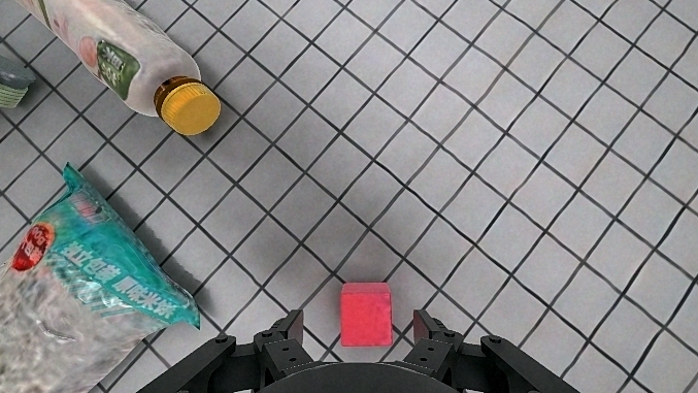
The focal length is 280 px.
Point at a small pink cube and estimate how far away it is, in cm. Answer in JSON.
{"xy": [370, 307], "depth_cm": 19.2}
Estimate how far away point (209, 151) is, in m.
0.25
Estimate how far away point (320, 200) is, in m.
0.24
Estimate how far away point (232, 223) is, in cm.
23.8
